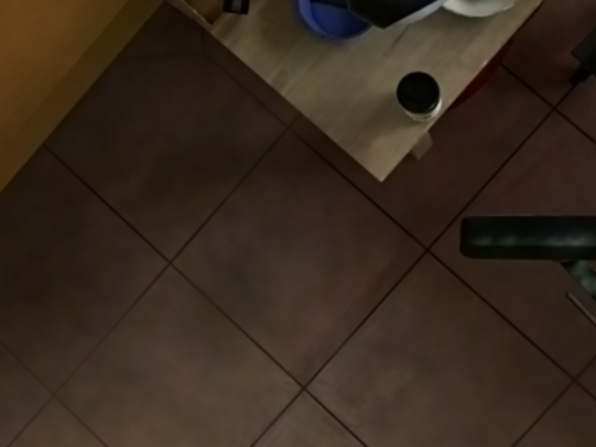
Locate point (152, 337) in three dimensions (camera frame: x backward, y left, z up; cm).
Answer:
(-265.2, 29.2, -22.9)

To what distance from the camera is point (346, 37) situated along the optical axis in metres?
1.62

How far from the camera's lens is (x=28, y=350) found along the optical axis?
2688 mm

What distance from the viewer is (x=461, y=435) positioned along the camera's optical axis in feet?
8.42

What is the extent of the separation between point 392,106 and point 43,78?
1220 mm

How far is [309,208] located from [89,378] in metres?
0.56

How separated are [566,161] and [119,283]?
0.91 metres

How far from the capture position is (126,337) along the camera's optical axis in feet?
8.72

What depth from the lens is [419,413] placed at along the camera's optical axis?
257.8 cm

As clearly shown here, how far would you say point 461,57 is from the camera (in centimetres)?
165.4

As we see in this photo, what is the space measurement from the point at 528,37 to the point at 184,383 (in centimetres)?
95.4

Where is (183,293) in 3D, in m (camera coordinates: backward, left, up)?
(-2.644, 0.229, -0.140)

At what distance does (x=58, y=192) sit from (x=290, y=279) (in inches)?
20.07

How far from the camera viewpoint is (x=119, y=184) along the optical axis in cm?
266.5

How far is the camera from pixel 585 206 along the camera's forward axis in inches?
99.93

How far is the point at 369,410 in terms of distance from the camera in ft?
8.50

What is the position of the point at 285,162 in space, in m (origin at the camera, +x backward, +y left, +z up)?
(-2.618, 0.024, 0.121)

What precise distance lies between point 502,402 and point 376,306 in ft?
0.97
